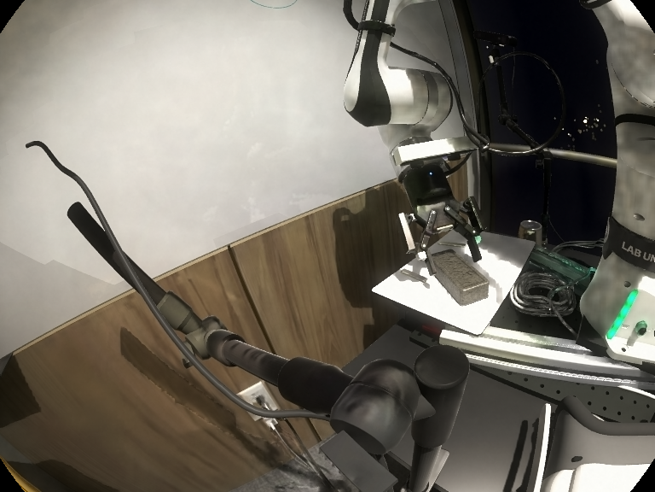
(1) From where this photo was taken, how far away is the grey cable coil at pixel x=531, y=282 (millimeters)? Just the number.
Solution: 401
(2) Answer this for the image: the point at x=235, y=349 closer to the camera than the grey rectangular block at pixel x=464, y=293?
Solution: yep
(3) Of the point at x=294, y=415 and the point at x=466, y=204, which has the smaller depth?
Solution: point at x=294, y=415
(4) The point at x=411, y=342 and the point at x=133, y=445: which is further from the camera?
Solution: point at x=133, y=445
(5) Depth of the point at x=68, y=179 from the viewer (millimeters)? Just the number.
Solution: 302
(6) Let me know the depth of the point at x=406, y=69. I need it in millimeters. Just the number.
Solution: 336
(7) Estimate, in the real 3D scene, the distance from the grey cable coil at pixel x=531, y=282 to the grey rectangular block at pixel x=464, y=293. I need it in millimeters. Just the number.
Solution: 206
